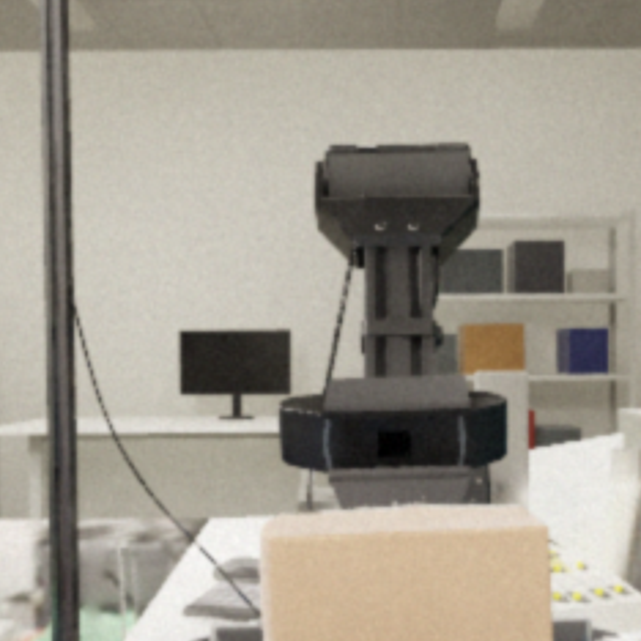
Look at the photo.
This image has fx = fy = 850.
**I'm wondering how far the surface at 294,601 is from the surface at 332,436. Answer in cm. Number only.**
15.7

**Does the camera see the surface at 332,436 at a greater distance than the surface at 420,190? Yes or no?**
No.

**does the surface at 69,261 sit further than 40cm away from the lens
Yes or no?**
Yes.

**Checking: how far is the surface at 417,368 from my camera right now? Answer in cm. Number only.**
46.8

